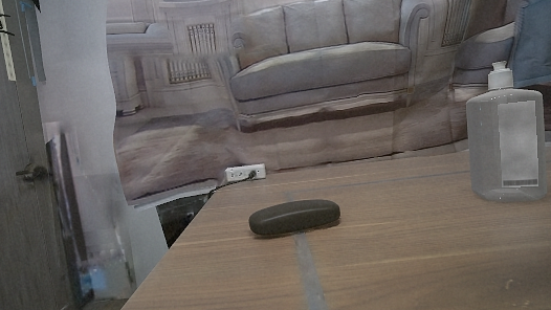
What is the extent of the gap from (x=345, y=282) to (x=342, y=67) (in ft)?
2.250

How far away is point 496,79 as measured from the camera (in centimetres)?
45.2

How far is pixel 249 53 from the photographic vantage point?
808 millimetres

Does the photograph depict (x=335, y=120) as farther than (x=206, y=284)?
Yes

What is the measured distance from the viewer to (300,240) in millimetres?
397

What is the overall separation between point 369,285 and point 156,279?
10.41 inches

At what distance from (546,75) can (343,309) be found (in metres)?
1.065

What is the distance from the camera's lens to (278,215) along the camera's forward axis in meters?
0.413

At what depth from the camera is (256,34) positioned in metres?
0.789

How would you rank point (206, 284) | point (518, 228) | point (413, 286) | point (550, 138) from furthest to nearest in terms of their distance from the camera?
1. point (550, 138)
2. point (518, 228)
3. point (206, 284)
4. point (413, 286)

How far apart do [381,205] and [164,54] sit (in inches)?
30.24

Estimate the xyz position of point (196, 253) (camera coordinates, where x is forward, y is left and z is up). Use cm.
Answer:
(38.5, 12.5, -15.3)

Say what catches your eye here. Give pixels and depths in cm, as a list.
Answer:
- black case [329, 212]: 42.8 cm
- dispenser bottle [509, 126]: 43.7 cm
- white power socket box [228, 177]: 85.1 cm

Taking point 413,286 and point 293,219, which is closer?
point 413,286

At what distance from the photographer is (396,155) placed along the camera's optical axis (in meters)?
0.955

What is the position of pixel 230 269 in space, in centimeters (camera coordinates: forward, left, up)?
(33.4, 6.1, -15.2)

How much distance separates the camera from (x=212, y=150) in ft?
2.877

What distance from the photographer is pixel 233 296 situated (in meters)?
0.281
